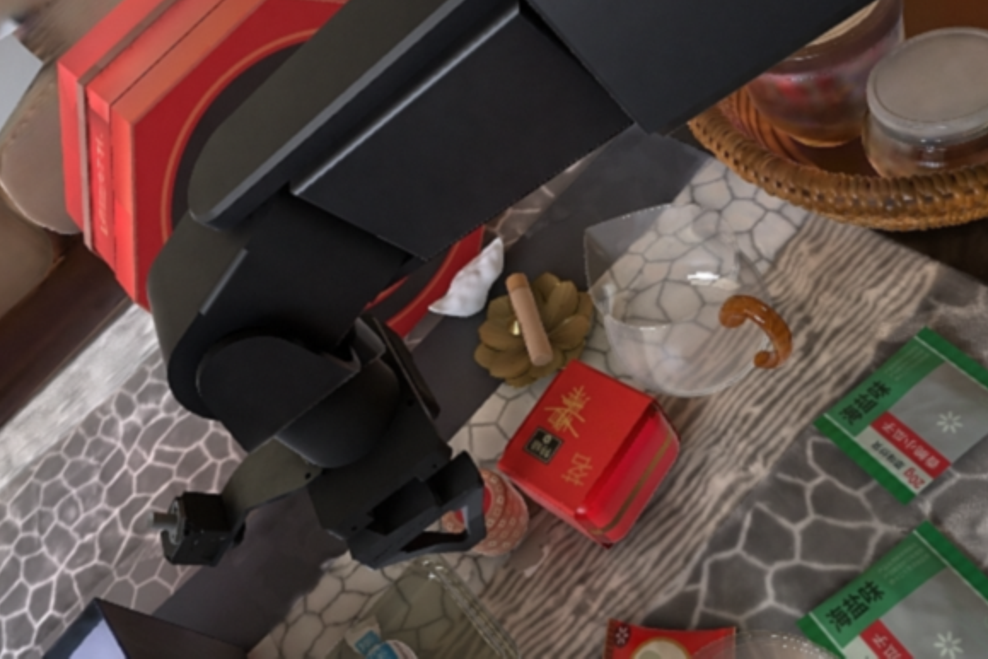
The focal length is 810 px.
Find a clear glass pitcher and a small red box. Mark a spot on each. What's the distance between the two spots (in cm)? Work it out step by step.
Clear glass pitcher: at (719, 306), depth ≈ 43.0 cm
Small red box: at (618, 444), depth ≈ 43.5 cm
Difference across the image ≈ 9.1 cm
Depth difference = 43.5 - 43.0 = 0.5 cm
Distance = sqrt(difference across the image^2 + depth difference^2) = sqrt(9.1^2 + 0.5^2) = 9.1 cm
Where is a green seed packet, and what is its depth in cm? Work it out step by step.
Position in the image: (939, 419)
Edge pixels: (858, 464), (977, 362)
Span in the image = sqrt((977 - 858)^2 + (464 - 362)^2) = 157 px
Physical span ≈ 8.5 cm
Depth = focal length * physical span / span in the image = 810 * 8.5 / 157 = 43.9 cm
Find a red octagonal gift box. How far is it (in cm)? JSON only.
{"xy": [193, 9], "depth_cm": 49.2}
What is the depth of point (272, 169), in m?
0.262
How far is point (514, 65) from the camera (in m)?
0.231
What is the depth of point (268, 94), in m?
0.277
